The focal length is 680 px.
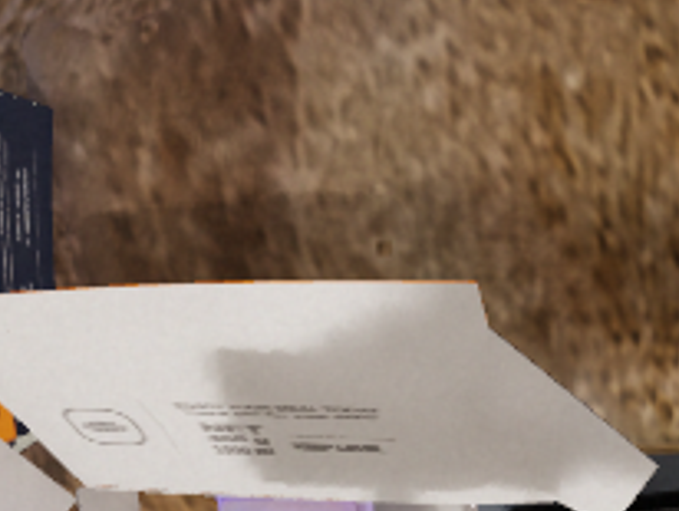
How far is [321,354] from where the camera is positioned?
0.597ft

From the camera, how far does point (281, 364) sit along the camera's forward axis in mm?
188

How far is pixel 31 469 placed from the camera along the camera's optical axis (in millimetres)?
253

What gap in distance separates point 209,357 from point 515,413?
0.091 meters

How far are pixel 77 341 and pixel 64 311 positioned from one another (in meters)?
0.017

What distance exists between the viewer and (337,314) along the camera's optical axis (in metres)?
0.167

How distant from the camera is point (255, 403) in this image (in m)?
0.210

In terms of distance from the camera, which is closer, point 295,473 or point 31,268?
point 295,473

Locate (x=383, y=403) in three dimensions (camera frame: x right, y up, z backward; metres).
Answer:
(0.013, -0.045, -0.200)

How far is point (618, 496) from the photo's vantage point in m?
0.209

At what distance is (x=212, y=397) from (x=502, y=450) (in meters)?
0.096

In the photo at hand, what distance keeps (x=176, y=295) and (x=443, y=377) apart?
76mm

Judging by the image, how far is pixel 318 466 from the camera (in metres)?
0.241

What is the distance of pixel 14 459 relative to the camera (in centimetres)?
24.4

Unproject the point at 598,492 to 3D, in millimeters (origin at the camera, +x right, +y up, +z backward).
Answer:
(90, -81, -212)
